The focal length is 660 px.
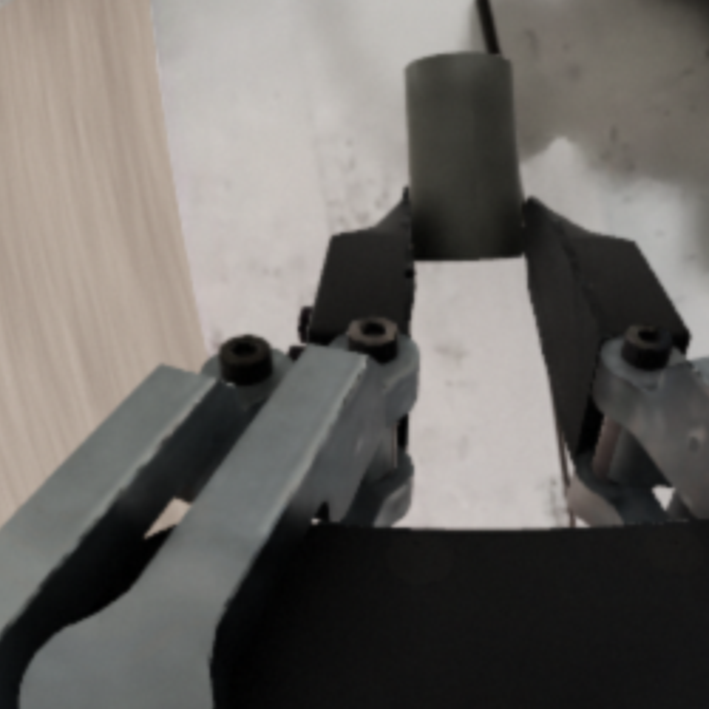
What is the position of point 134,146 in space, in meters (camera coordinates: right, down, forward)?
(-0.183, -0.166, 0.503)

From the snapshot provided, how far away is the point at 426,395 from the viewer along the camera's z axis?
7.67 inches

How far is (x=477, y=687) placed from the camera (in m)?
0.038

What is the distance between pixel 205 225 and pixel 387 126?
6.7 cm

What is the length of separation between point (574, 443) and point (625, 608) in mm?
41

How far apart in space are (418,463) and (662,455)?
14.2 centimetres

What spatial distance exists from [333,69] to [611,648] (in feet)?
0.580

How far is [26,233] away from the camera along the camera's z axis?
562 mm

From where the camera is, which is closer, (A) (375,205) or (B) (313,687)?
(B) (313,687)

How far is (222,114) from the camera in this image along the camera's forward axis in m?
0.195

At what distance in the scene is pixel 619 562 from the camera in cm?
4.5

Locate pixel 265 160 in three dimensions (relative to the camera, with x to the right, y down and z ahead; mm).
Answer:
(-28, -59, 194)

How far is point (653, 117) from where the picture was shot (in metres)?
0.156

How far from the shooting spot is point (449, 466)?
0.649 ft

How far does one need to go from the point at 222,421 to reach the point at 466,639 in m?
0.028

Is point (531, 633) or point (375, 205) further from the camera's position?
point (375, 205)

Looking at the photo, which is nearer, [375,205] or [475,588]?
[475,588]

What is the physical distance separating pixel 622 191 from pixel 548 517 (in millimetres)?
98

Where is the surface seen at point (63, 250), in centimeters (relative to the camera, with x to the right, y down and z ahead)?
(-26.2, -8.5, 55.0)

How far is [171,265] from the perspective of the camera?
515mm

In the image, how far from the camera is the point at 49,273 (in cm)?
56.1
